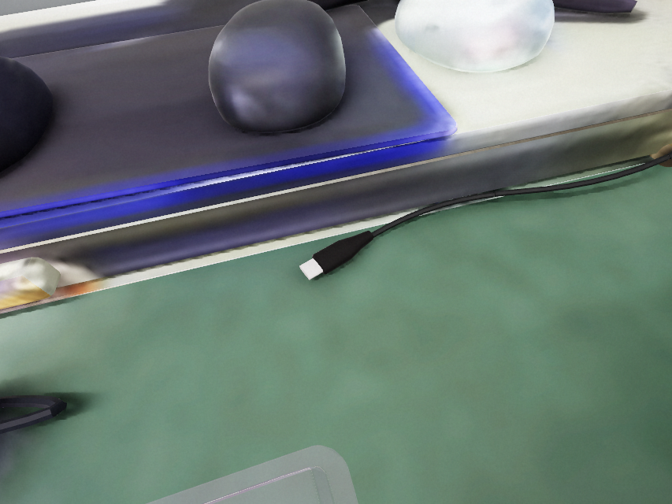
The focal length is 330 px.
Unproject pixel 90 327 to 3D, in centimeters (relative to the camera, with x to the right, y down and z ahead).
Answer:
(-10.1, 3.1, 13.7)

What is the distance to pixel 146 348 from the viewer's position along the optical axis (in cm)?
12.8

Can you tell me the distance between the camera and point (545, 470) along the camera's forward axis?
9.3cm

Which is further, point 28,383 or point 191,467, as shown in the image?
point 28,383

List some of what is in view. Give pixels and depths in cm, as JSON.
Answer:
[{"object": "black mouse", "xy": [297, 83], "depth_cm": 12.3}, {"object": "black cable plug", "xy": [330, 262], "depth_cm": 13.7}]

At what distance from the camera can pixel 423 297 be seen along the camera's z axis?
0.431 ft

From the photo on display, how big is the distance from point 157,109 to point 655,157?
253 mm

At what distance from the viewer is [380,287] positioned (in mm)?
136

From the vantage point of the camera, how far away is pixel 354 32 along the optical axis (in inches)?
8.16

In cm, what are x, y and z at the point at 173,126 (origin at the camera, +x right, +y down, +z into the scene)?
(-7.4, -5.7, 15.0)

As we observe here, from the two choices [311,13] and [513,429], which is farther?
[311,13]

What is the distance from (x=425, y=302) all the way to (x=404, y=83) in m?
0.104

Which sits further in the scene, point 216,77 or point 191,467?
point 216,77

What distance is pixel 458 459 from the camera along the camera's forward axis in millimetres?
96

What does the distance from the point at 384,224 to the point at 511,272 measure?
2.30 inches

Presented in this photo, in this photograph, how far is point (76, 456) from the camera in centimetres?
10.6

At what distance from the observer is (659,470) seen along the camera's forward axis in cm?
9.1

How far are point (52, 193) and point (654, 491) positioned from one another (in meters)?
0.215
